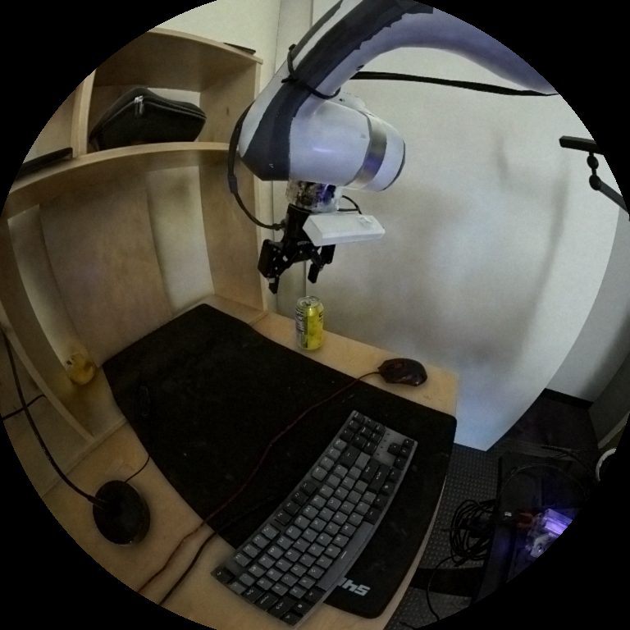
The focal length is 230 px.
[request] Roughly how far is the small yellow toy @ (x=80, y=365) from the black zipped case @ (x=153, y=125) in the actual scene? Tell me briefly.
[reply] Estimated: 55.7 cm.
[request] Roughly how far is the point at (x=206, y=527) from the yellow can @ (x=312, y=309) in the actual scene? Tell me briefly.
[reply] Estimated: 46.3 cm.
[request] Roughly how far is the point at (x=105, y=257) from the point at (x=192, y=356) in the actual scene? Tell me briefly.
[reply] Estimated: 34.9 cm.
[request] Roughly how far is the point at (x=212, y=540) from the black desk mat @ (x=241, y=401) in the actual scene? Tell me briefly.
[reply] Estimated: 27.4 cm.
[request] Roughly how far is the point at (x=110, y=344) from the point at (x=472, y=161) in the actual scene? Tell me briefly.
[reply] Estimated: 117.8 cm.
[request] Tell me the distance between the camera and the small yellow toy @ (x=80, y=365). Tell me briefly.
[reply] The camera is 33.9 cm from the small yellow toy @ (x=80, y=365).
[request] closest to cam between the yellow can @ (x=312, y=309) and the black desk mat @ (x=241, y=401)? Tell me briefly.
[reply] Pretty sure it's the black desk mat.
[request] What's farther from the viewpoint: the point at (x=472, y=161) or the black zipped case @ (x=153, y=125)? Tell me briefly.
[reply] It would be the point at (x=472, y=161).
